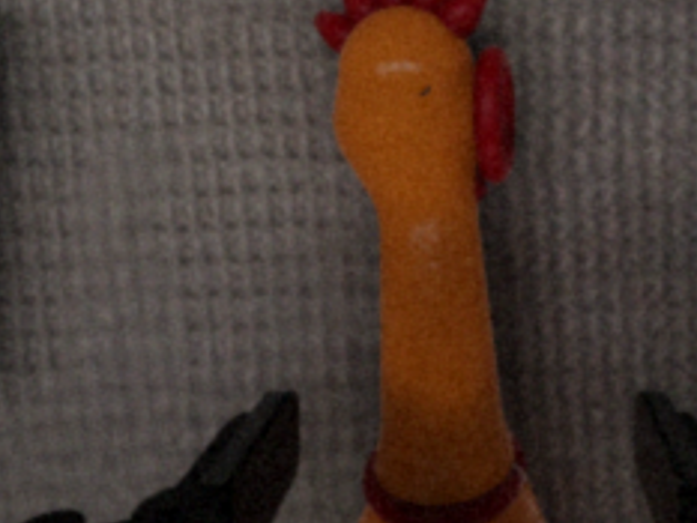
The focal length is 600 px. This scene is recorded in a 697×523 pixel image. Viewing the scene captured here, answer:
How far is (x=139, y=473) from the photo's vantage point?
25.4 centimetres

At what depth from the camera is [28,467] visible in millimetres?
262

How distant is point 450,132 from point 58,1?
0.14 meters

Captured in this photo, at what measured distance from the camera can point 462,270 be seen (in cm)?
16.5

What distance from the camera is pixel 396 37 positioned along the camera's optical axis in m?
0.15

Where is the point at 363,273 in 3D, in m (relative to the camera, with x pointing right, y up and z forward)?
(0.008, -0.002, 0.215)

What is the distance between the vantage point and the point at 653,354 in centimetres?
20.0

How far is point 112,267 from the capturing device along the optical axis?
233 millimetres

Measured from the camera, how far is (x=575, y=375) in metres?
0.21

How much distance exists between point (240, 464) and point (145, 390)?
0.377 ft

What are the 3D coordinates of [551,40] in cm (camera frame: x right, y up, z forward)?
(6.6, 7.2, 17.6)

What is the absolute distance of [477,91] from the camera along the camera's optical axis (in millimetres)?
151

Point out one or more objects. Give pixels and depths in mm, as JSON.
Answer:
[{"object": "orange rubber chicken", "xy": [411, 144], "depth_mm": 156}]

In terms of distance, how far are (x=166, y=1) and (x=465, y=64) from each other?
106 millimetres
